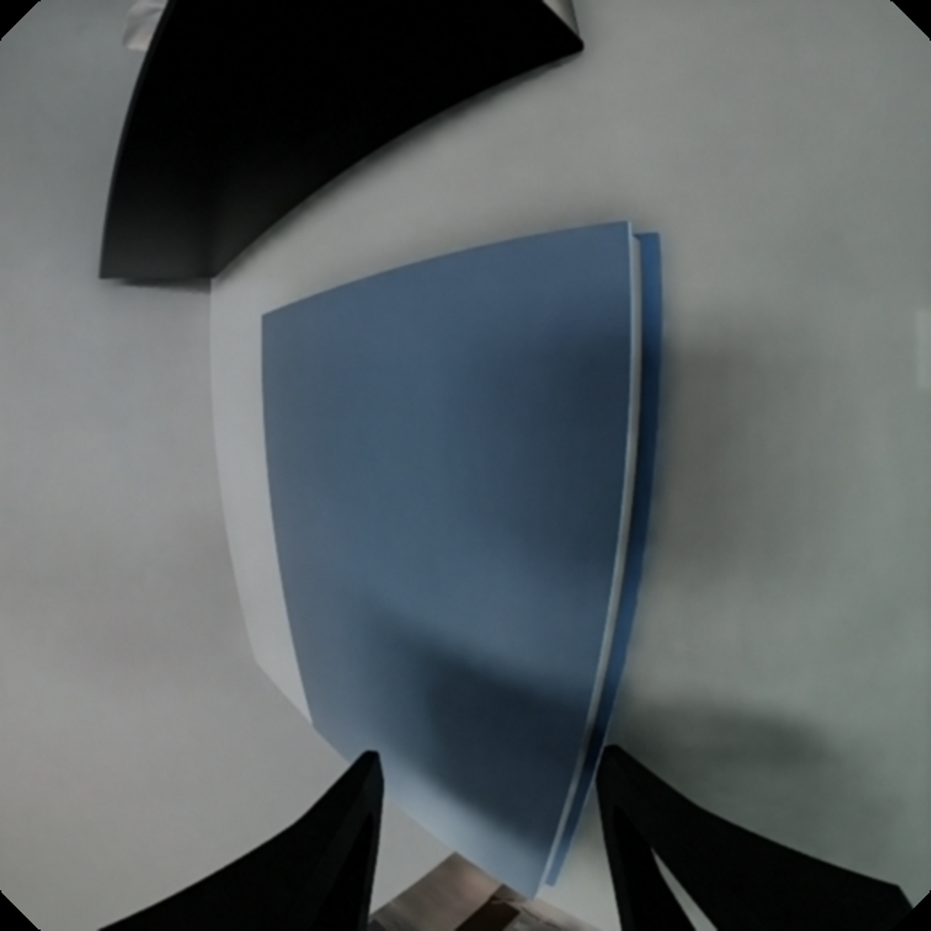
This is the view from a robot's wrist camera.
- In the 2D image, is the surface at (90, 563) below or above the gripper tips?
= above
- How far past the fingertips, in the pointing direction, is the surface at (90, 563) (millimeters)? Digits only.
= 111
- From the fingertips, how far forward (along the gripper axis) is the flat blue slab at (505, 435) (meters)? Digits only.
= 0.013
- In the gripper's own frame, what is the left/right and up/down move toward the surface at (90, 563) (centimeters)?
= left 24.2, down 1.1
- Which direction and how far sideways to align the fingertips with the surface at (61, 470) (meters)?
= left 0.247
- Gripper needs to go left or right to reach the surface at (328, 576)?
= left
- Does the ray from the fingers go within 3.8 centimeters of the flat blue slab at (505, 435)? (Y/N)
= N
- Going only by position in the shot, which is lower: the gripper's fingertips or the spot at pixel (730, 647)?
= the gripper's fingertips
